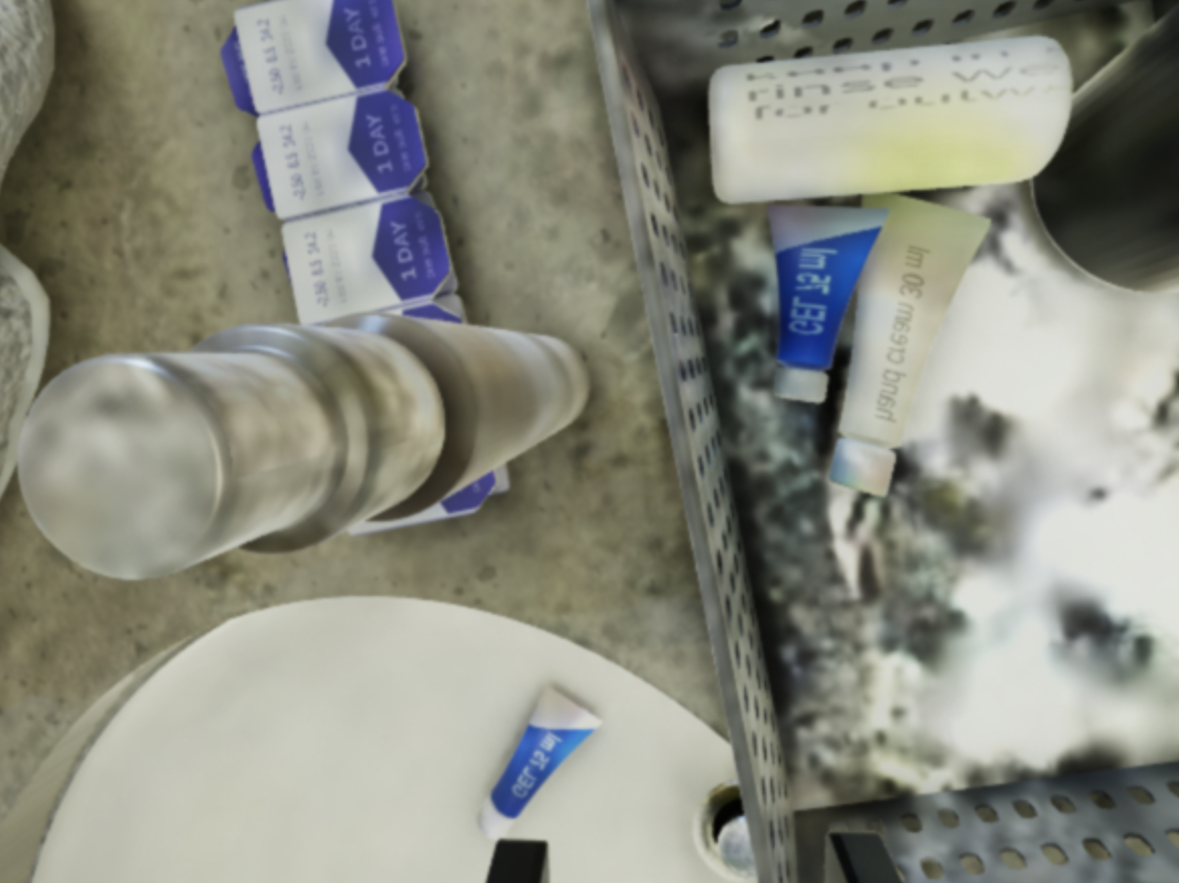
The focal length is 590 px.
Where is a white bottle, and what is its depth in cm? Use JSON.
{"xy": [809, 136], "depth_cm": 13.3}
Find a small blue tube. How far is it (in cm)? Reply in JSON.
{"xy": [838, 235], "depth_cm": 15.4}
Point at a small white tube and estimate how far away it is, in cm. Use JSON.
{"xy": [898, 310], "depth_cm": 15.1}
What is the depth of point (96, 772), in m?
0.23
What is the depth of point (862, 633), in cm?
16.9
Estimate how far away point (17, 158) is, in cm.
17.9
